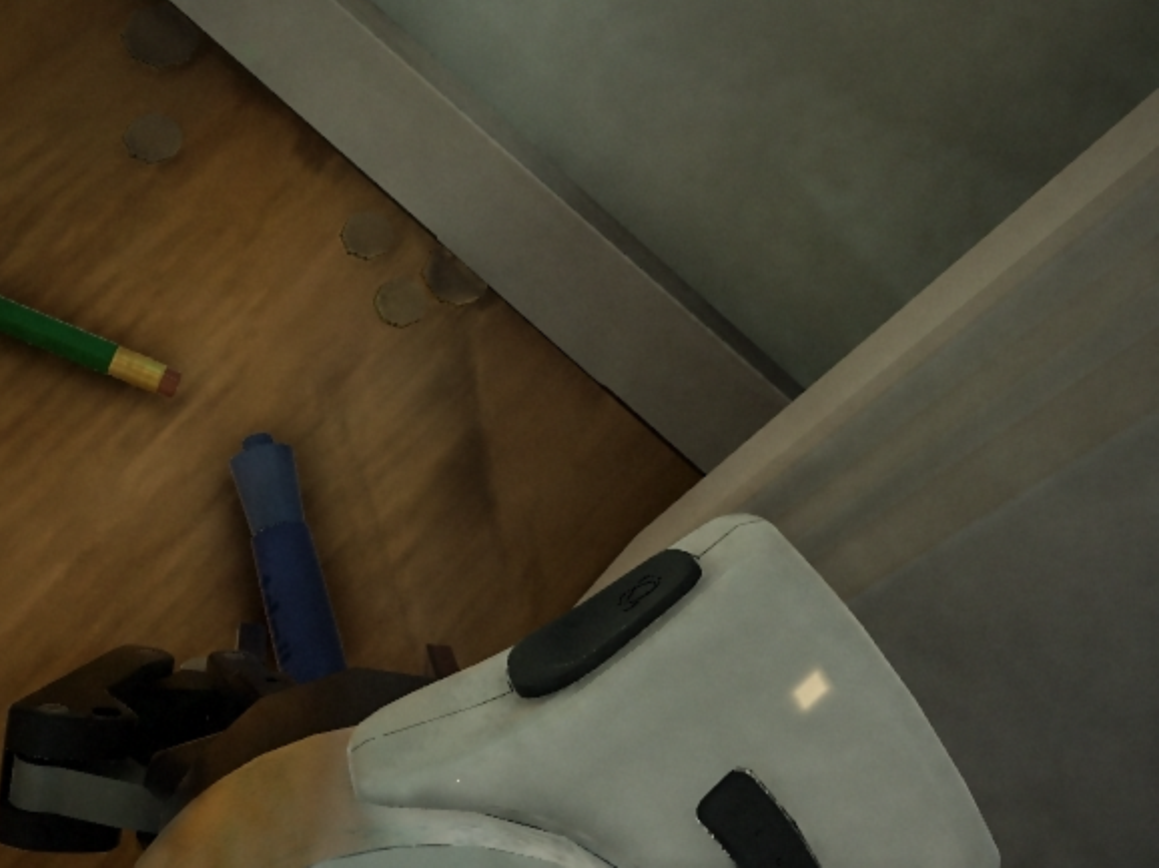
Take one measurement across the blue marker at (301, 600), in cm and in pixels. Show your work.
True size ~ 1.8 cm
Endpoints: (264, 610), (328, 594)
Size in pixels = sqrt((328 - 264)**2 + (610 - 594)**2) = 66 px
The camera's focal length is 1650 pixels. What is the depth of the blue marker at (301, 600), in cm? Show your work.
Distance = focal length * true size / size in pixels = 1650 * 1.8 / 66 = 45.0 cm
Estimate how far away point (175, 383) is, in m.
0.465
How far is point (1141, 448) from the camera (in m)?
0.254
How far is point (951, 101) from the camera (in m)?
0.383
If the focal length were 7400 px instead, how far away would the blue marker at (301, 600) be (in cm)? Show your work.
Distance = focal length * true size / size in pixels = 7400 * 1.8 / 66 = 201.8 cm
